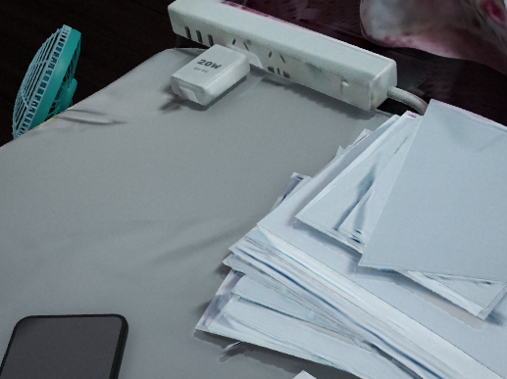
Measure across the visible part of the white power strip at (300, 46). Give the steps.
Real size: about 4.4 cm
Edges: (289, 79), (307, 28)
Apparent size = sqrt((307 - 289)^2 + (79 - 28)^2) = 54 px
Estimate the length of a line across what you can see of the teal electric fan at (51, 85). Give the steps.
Real size: about 4.9 cm
Edges: (24, 76), (73, 93)
Apparent size = sqrt((73 - 24)^2 + (93 - 76)^2) = 52 px
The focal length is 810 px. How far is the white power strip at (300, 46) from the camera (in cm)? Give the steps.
Depth = focal length * real size / apparent size = 810 * 4.4 / 54 = 66.0 cm
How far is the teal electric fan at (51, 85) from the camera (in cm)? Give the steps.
Depth = focal length * real size / apparent size = 810 * 4.9 / 52 = 76.3 cm
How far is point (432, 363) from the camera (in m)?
0.448
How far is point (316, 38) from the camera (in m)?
0.656
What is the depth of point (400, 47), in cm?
67.1
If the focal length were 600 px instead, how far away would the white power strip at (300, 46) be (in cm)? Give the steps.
Depth = focal length * real size / apparent size = 600 * 4.4 / 54 = 48.9 cm
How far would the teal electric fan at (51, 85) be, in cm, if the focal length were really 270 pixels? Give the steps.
Depth = focal length * real size / apparent size = 270 * 4.9 / 52 = 25.4 cm
